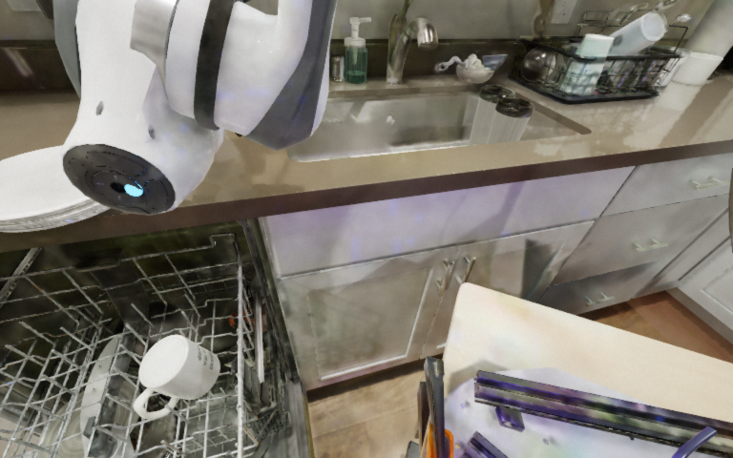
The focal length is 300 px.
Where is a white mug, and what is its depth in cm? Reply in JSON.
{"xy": [176, 358], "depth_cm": 48.3}
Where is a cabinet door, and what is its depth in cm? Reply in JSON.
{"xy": [352, 343], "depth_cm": 88.1}
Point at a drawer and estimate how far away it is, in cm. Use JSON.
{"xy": [627, 238], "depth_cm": 92.5}
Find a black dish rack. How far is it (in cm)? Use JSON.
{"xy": [587, 76], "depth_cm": 80.3}
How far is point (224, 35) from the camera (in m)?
0.201
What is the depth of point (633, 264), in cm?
107.6
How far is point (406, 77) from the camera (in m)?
0.994
